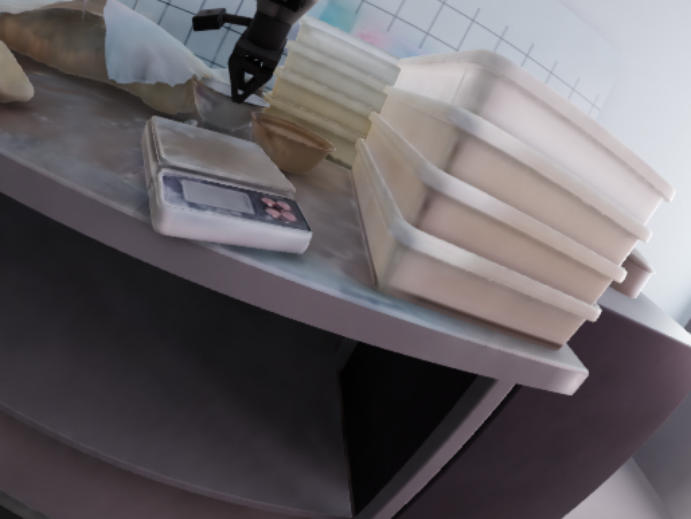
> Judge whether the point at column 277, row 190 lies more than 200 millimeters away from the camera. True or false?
true
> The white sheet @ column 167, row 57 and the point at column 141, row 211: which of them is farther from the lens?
The white sheet @ column 167, row 57 is more distant.
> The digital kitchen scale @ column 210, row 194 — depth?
About 340 millimeters from the camera.
